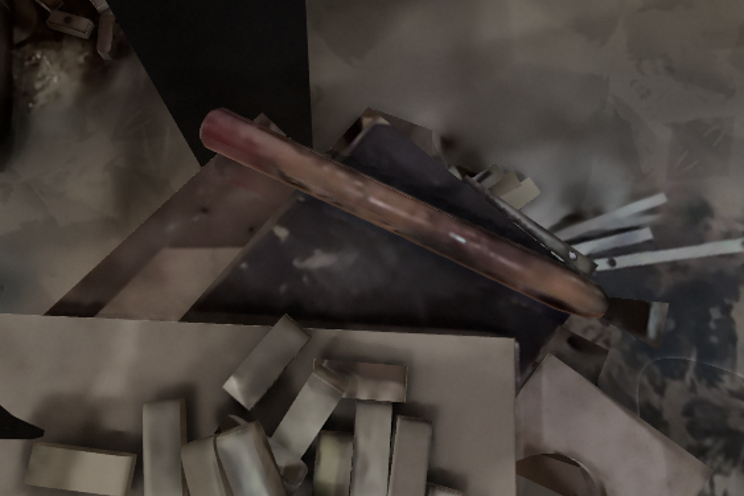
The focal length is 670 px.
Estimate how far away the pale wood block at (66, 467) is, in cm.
40.2
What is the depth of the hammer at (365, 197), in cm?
47.5
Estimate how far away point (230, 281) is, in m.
0.483
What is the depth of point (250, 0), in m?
0.514
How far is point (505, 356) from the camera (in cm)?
46.9
